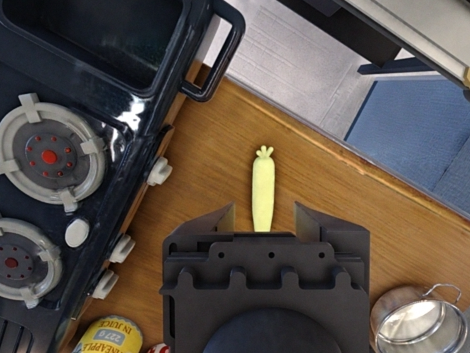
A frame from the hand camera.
Up or down, and how much, to bring the fingers in line with the silver metal pot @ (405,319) in the wrist camera picture? down 15.5 cm
Up or down, and how much, to bring the fingers in line with pixel (469,20) in the wrist camera picture? up 15.3 cm
Up or down, and how much, to bring the fingers in line with pixel (7,179) in the wrist camera picture? up 2.1 cm
